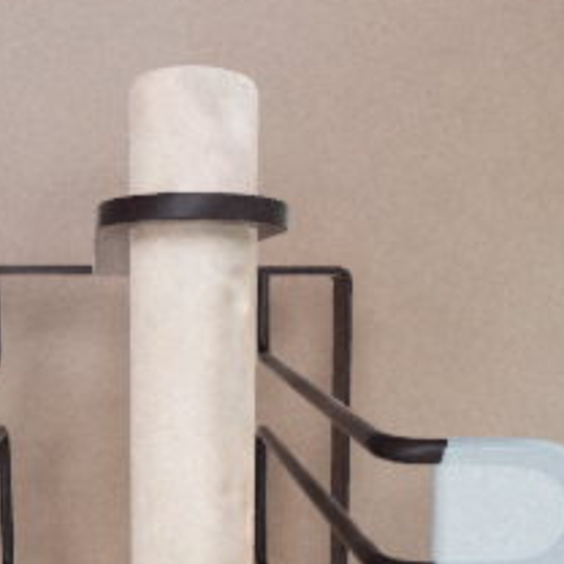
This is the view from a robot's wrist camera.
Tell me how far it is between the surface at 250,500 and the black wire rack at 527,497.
approx. 0.046 m

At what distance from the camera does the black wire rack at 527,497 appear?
approx. 0.117 m

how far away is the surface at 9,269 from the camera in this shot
approx. 0.240 m

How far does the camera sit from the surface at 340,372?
approx. 0.262 m

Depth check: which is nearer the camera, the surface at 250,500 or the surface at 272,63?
the surface at 250,500

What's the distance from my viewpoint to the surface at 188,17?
approx. 0.296 m

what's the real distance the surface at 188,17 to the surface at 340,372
approx. 0.124 m

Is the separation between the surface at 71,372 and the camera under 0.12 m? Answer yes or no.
no

